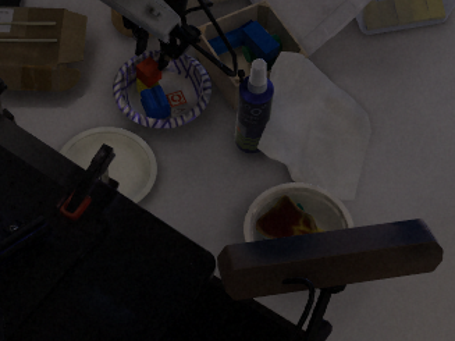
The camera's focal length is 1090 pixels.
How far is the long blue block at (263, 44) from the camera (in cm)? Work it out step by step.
True span ≈ 6.8 cm
Endpoints: (245, 26), (275, 56)
Span in the image = √((275 - 245)² + (56 - 26)²) = 42 px
Distance from the camera = focal length · true span / span in the image = 1090 · 6.8 / 42 = 176.5 cm
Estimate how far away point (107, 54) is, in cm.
177.3
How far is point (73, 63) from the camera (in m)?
1.761
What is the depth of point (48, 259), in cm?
138.3
